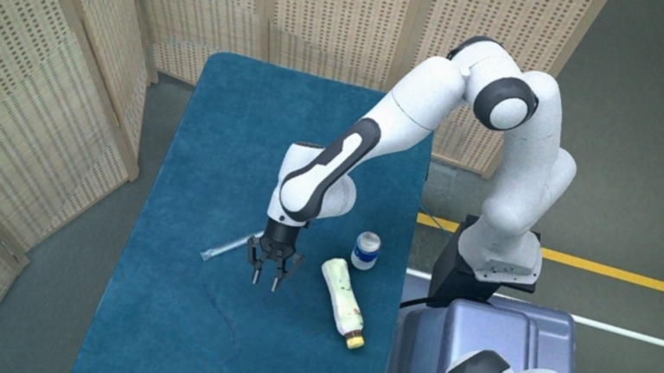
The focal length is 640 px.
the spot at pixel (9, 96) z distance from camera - 1.75 m
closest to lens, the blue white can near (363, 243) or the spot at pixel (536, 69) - The blue white can near (363, 243)
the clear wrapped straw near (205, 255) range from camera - 1.62 m
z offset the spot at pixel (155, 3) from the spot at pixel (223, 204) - 0.64 m
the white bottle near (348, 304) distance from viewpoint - 1.53 m
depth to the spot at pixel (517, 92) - 1.09 m
